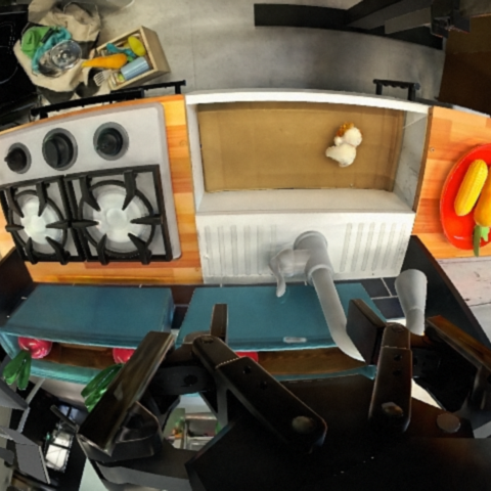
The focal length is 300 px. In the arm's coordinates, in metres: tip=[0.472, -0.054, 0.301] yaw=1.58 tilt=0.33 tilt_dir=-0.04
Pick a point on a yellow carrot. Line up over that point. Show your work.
Yellow carrot: at (489, 203)
Going straight down, the gripper lands at: (260, 159)
Gap right in the image ≈ 0.346 m
Gap up in the image ≈ -0.005 m
Image right, in the arm's axes = (cos(yaw), sin(yaw)) = (cos(1.58), sin(1.58)) = (-0.009, 1.000)
Image up, in the arm's axes = (-sin(yaw), cos(yaw)) = (-1.000, -0.009)
Move = gap right × image right + gap up × image up = 0.346 × (-0.009, 1.000) + (-0.005) × (-1.000, -0.009) = (0.002, 0.346) m
Target = tip + move = (0.472, -0.054) + (0.002, 0.346) = (0.474, 0.292) m
Length of the move = √(0.002² + 0.346²) = 0.346 m
Lined up already (within 0.02 m)? 0.346 ≥ 0.02, so no
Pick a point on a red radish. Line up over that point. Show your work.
Red radish: at (24, 358)
Going straight down, the gripper lands at: (260, 159)
Gap right in the image ≈ -0.325 m
Gap up in the image ≈ -0.172 m
Image right, in the arm's axes = (cos(yaw), sin(yaw)) = (cos(1.58), sin(1.58)) = (-0.009, 1.000)
Image up, in the arm's axes = (-sin(yaw), cos(yaw)) = (-1.000, -0.009)
Move = gap right × image right + gap up × image up = -0.325 × (-0.009, 1.000) + (-0.172) × (-1.000, -0.009) = (0.175, -0.323) m
Target = tip + move = (0.472, -0.054) + (0.175, -0.323) = (0.647, -0.377) m
Length of the move = √(0.175² + (-0.323)²) = 0.367 m
Lined up already (within 0.02 m)? 0.367 ≥ 0.02, so no
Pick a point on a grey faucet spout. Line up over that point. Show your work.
Grey faucet spout: at (338, 318)
Going straight down, the gripper lands at: (260, 159)
Gap right in the image ≈ 0.067 m
Gap up in the image ≈ -0.088 m
Image right, in the arm's axes = (cos(yaw), sin(yaw)) = (cos(1.58), sin(1.58)) = (-0.009, 1.000)
Image up, in the arm's axes = (-sin(yaw), cos(yaw)) = (-1.000, -0.009)
Move = gap right × image right + gap up × image up = 0.067 × (-0.009, 1.000) + (-0.088) × (-1.000, -0.009) = (0.087, 0.068) m
Target = tip + move = (0.472, -0.054) + (0.087, 0.068) = (0.559, 0.014) m
Length of the move = √(0.087² + 0.068²) = 0.110 m
Lined up already (within 0.02 m)? 0.110 ≥ 0.02, so no
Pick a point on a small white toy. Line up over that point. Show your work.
Small white toy: at (347, 135)
Going straight down, the gripper lands at: (260, 159)
Gap right in the image ≈ 0.124 m
Gap up in the image ≈ 0.049 m
Image right, in the arm's axes = (cos(yaw), sin(yaw)) = (cos(1.58), sin(1.58)) = (-0.009, 1.000)
Image up, in the arm's axes = (-sin(yaw), cos(yaw)) = (-1.000, -0.009)
Move = gap right × image right + gap up × image up = 0.124 × (-0.009, 1.000) + 0.049 × (-1.000, -0.009) = (-0.050, 0.124) m
Target = tip + move = (0.472, -0.054) + (-0.050, 0.124) = (0.422, 0.070) m
Length of the move = √((-0.050)² + 0.124²) = 0.134 m
Lined up already (within 0.02 m)? 0.134 ≥ 0.02, so no
